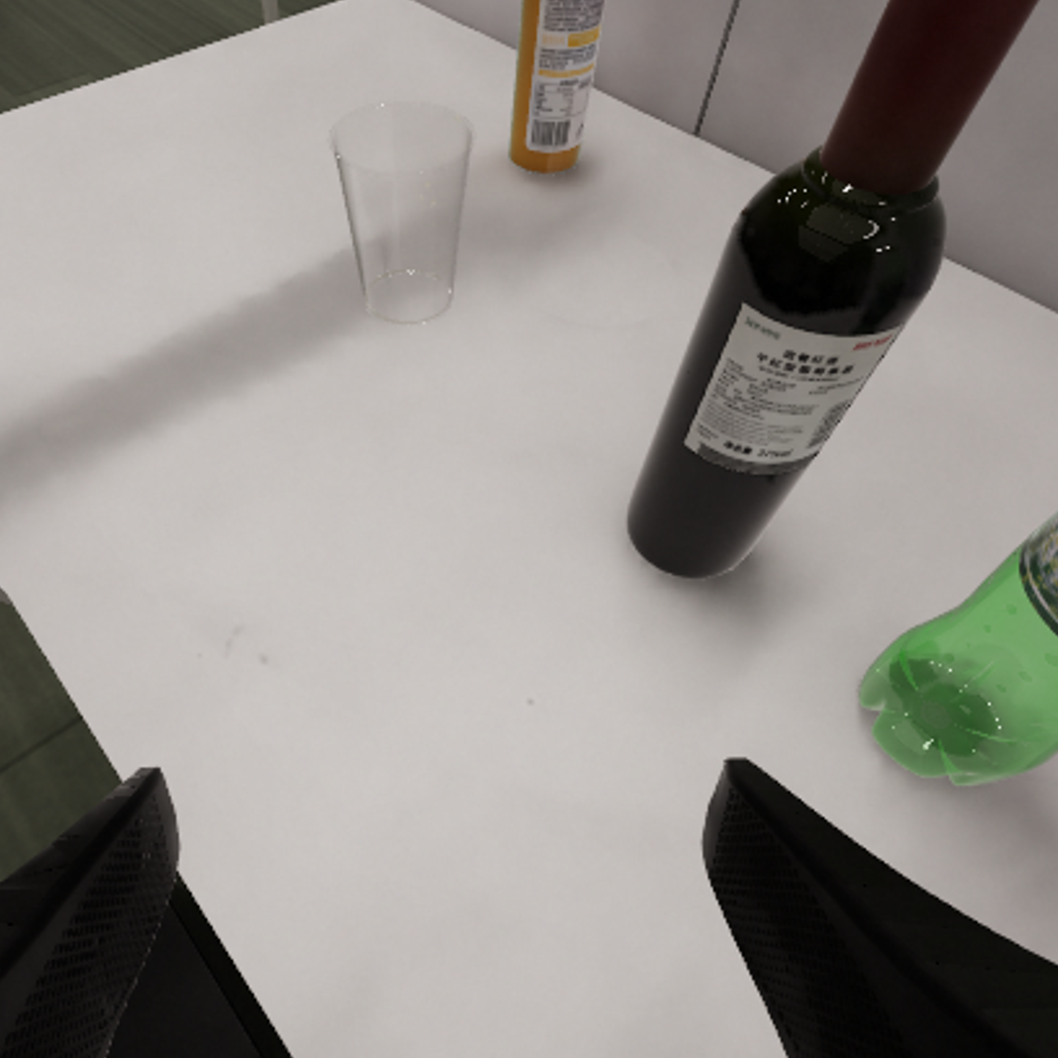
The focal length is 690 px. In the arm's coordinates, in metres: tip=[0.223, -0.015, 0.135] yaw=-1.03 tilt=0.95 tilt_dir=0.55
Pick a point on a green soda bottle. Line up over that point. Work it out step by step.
Green soda bottle: at (1043, 626)
Where the gripper would land: (438, 902)
Gap right in the image ≈ 0.176 m
Gap up in the image ≈ 0.061 m
Image right, in the arm's axes = (cos(yaw), sin(yaw)) = (cos(-1.03), sin(-1.03)) = (0.515, -0.857)
Image up, in the arm's axes = (-sin(yaw), cos(yaw)) = (0.857, 0.515)
Move = gap right × image right + gap up × image up = 0.176 × (0.515, -0.857) + 0.061 × (0.857, 0.515) = (0.143, -0.119) m
New position = tip + move = (0.223, -0.015) + (0.143, -0.119) = (0.366, -0.134) m
Length of the move = √(0.143² + (-0.119)²) = 0.186 m
Lined up before the move (within 0.02 m)? 0.186 ≥ 0.02, so no
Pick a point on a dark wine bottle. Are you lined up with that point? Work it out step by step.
Dark wine bottle: at (729, 431)
Where the gripper would land: (438, 902)
Gap right in the image ≈ 0.104 m
Gap up in the image ≈ 0.143 m
Image right, in the arm's axes = (cos(yaw), sin(yaw)) = (cos(-1.03), sin(-1.03)) = (0.515, -0.857)
Image up, in the arm's axes = (-sin(yaw), cos(yaw)) = (0.857, 0.515)
Move = gap right × image right + gap up × image up = 0.104 × (0.515, -0.857) + 0.143 × (0.857, 0.515) = (0.176, -0.015) m
New position = tip + move = (0.223, -0.015) + (0.176, -0.015) = (0.399, -0.030) m
Length of the move = √(0.176² + (-0.015)²) = 0.177 m
Lined up (within 0.02 m)? 0.177 ≥ 0.02, so no
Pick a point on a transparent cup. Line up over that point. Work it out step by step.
Transparent cup: at (411, 273)
Where the gripper would land: (438, 902)
Gap right in the image ≈ -0.014 m
Gap up in the image ≈ 0.317 m
Image right, in the arm's axes = (cos(yaw), sin(yaw)) = (cos(-1.03), sin(-1.03)) = (0.515, -0.857)
Image up, in the arm's axes = (-sin(yaw), cos(yaw)) = (0.857, 0.515)
Move = gap right × image right + gap up × image up = -0.014 × (0.515, -0.857) + 0.317 × (0.857, 0.515) = (0.264, 0.175) m
New position = tip + move = (0.223, -0.015) + (0.264, 0.175) = (0.487, 0.160) m
Length of the move = √(0.264² + 0.175²) = 0.317 m
Lined up before the move (within 0.02 m)? 0.317 ≥ 0.02, so no
